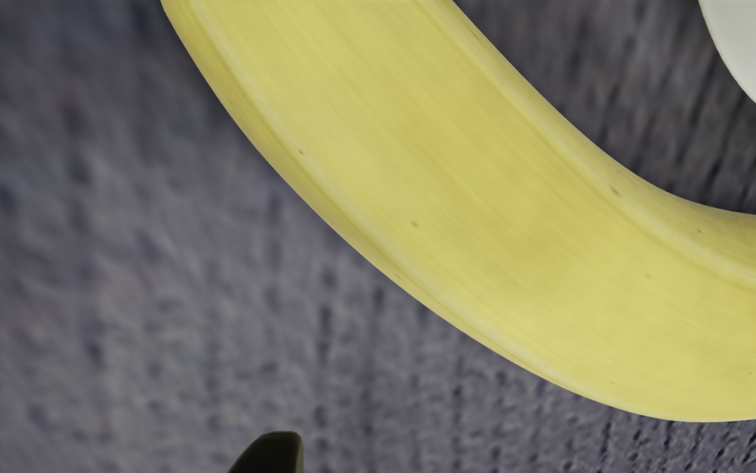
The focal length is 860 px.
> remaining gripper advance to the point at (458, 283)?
It's 0.8 in.
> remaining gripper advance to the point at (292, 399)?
It's 1.7 in.
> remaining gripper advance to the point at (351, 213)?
It's 0.8 in.
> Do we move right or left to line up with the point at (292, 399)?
Left.
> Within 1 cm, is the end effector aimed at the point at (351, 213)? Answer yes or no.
No.
